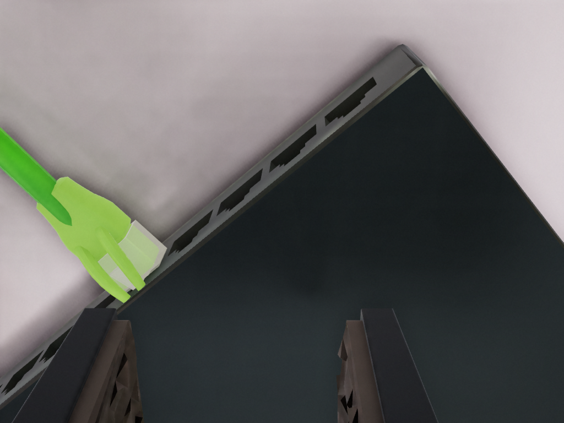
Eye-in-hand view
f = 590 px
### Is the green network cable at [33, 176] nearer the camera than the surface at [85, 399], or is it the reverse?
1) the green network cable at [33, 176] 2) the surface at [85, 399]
2

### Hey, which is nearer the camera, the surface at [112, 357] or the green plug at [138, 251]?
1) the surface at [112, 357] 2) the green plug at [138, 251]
1

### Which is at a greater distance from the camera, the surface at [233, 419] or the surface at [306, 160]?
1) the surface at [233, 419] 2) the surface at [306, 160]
1

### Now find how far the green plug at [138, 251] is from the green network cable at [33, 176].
25 millimeters.

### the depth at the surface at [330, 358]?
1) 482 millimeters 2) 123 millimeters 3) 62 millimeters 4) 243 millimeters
2

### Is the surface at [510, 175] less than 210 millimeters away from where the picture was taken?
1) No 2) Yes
2

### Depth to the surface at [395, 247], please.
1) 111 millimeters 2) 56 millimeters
1

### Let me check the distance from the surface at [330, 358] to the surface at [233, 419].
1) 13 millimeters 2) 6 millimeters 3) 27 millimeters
3

